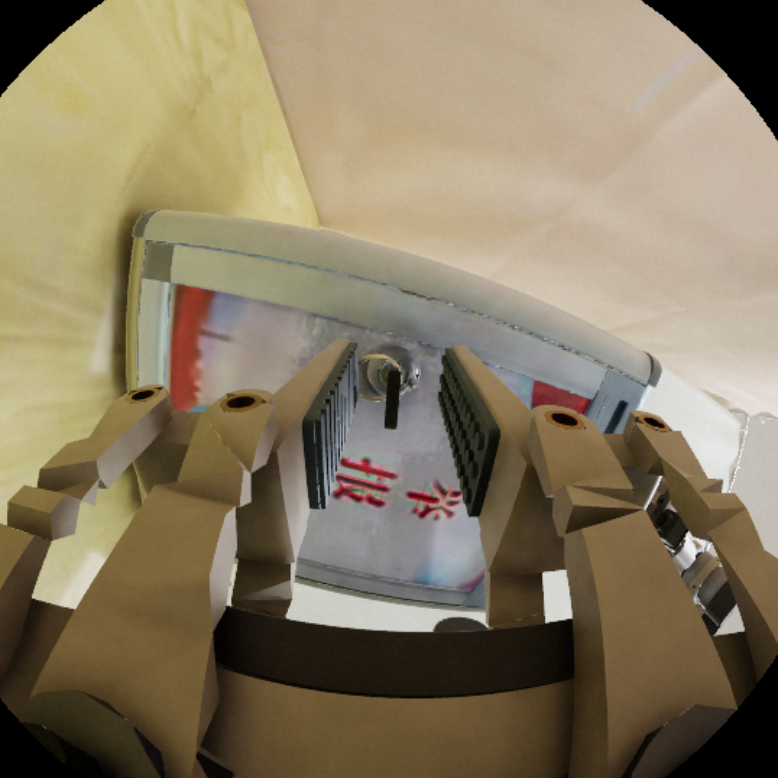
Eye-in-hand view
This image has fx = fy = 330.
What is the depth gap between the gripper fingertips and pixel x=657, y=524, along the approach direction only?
48 millimeters

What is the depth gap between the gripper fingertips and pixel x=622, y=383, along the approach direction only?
32 millimeters

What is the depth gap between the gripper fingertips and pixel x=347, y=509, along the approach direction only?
31 millimeters

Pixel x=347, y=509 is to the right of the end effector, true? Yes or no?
no

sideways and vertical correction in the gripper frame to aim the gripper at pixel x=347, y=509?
24 millimeters left, 85 millimeters down

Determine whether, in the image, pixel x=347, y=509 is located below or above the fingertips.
below

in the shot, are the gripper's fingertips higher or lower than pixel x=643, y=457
higher

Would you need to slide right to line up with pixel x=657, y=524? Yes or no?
yes

